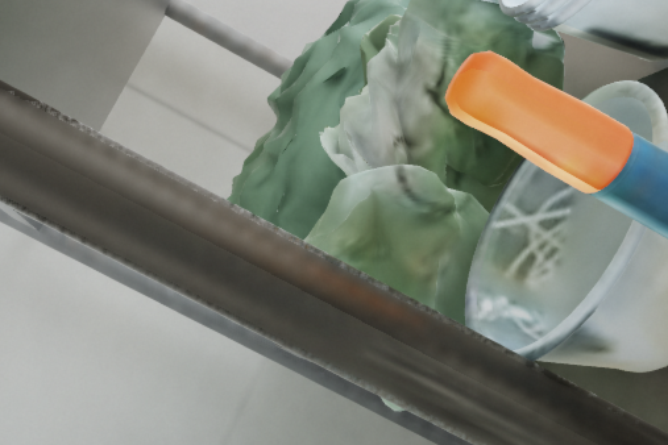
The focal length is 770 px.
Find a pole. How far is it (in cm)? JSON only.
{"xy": [594, 137], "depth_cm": 29.6}
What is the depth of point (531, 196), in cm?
49.0
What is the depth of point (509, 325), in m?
0.445
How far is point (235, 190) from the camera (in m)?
0.879
